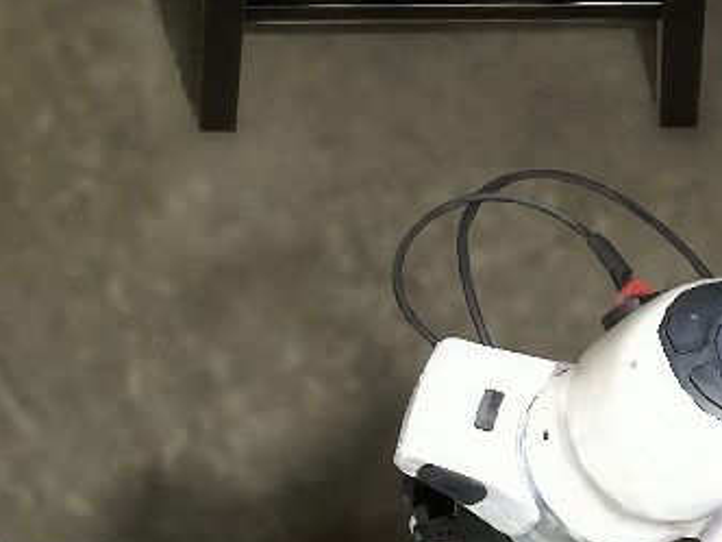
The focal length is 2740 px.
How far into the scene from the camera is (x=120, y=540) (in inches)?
93.52

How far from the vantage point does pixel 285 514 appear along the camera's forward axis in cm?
237.6

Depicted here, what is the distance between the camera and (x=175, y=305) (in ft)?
7.909

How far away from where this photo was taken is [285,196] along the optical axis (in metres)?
2.426

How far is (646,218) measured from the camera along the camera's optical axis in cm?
133.1

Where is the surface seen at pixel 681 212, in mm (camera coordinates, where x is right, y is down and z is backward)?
(282, -52, -2415)

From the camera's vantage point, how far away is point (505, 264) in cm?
241.0

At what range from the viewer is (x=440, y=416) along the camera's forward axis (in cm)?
120.4

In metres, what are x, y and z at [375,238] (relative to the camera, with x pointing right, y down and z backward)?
(0.012, -0.029, -2.417)

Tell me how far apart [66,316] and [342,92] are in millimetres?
316

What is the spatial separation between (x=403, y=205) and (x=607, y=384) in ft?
4.303

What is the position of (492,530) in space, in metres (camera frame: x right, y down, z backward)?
(0.060, 0.117, -1.247)

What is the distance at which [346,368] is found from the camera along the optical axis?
2.397 m

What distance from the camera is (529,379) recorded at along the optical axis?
1.216m
